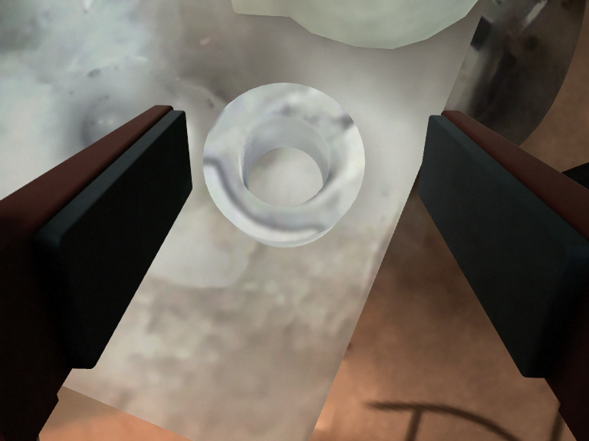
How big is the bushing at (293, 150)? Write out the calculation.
True size ~ 3.8 cm
Opposite edges: (230, 221), (337, 102)
Size in the image = sqrt((337 - 230)**2 + (221 - 102)**2) = 160 px
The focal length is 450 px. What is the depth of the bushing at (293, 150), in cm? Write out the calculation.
Depth = focal length * true size / size in the image = 450 * 3.8 / 160 = 10.7 cm
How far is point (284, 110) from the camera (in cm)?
10.7
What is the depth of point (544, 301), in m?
0.05
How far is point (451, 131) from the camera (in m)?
0.09
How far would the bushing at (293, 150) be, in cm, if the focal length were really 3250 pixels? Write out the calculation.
Depth = focal length * true size / size in the image = 3250 * 3.8 / 160 = 77.2 cm
